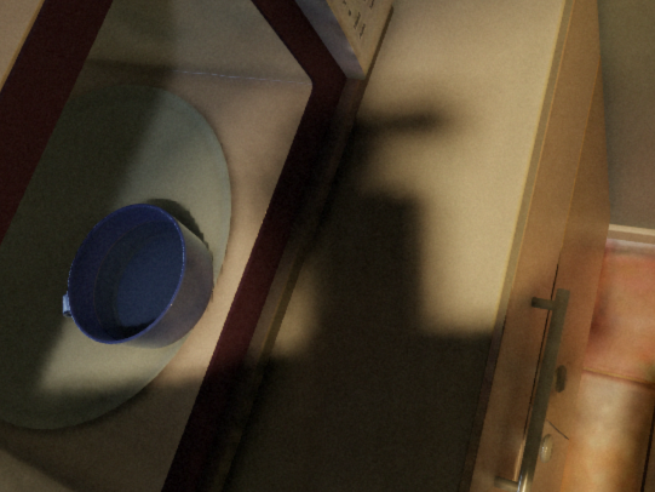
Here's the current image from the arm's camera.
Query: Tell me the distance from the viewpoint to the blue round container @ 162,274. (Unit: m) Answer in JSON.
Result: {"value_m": 0.499}
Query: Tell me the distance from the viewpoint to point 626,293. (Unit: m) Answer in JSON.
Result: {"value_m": 1.329}
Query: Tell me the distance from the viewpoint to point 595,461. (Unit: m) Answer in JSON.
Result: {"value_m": 1.256}
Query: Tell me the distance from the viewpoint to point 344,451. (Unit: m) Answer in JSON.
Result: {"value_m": 0.496}
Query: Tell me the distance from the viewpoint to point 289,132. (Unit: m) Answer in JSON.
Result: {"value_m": 0.537}
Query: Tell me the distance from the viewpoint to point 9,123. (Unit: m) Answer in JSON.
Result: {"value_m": 0.309}
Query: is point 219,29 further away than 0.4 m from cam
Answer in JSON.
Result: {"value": true}
